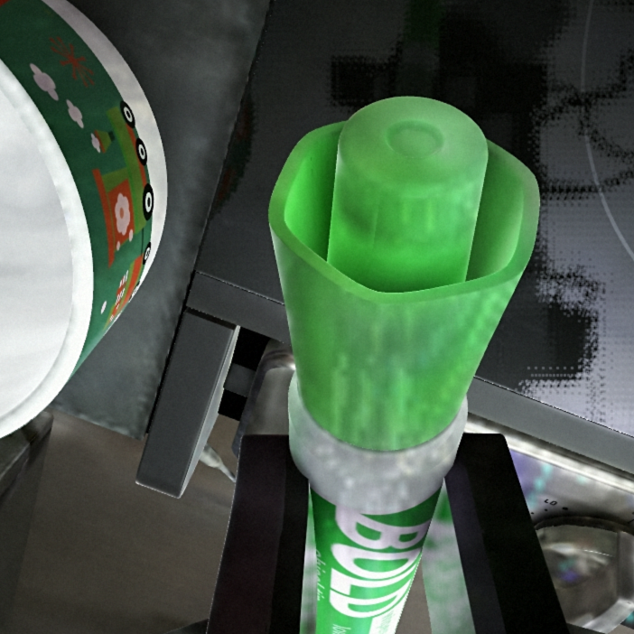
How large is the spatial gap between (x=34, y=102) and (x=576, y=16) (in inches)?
5.69

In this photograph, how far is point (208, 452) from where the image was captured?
0.942m

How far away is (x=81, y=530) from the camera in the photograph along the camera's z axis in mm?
1571

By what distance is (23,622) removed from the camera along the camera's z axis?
172.0cm

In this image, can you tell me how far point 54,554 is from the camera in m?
1.611

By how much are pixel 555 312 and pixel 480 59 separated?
8.4cm

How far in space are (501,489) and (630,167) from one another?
0.570ft

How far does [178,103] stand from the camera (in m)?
0.233

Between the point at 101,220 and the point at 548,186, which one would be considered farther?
the point at 548,186

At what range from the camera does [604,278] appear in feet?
0.762

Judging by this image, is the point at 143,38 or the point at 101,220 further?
the point at 143,38

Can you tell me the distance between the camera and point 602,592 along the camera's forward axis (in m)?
0.269

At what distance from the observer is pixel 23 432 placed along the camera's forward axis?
130.4 cm

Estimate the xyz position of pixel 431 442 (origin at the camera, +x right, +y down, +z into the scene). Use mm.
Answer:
(10, 11, 66)

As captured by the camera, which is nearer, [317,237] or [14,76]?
[317,237]

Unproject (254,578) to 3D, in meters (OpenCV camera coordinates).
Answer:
(-0.005, 0.022, 0.063)

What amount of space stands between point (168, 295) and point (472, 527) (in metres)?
0.208

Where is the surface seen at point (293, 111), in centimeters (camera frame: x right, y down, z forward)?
(-0.7, -6.2, 22.4)

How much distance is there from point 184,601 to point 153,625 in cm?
11.6

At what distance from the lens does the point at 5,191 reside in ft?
0.806

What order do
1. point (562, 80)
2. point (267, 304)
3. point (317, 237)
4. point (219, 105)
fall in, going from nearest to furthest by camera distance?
point (317, 237) < point (562, 80) < point (219, 105) < point (267, 304)

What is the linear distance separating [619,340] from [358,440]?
0.201m

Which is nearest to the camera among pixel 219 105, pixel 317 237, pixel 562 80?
pixel 317 237
